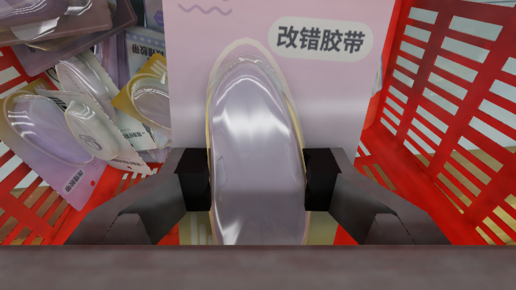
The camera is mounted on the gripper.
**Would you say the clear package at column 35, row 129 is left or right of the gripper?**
left

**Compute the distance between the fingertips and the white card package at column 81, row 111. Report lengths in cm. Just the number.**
21.2

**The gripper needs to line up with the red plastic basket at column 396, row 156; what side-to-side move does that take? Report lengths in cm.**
16.8 right

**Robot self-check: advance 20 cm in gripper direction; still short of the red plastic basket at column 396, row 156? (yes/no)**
no

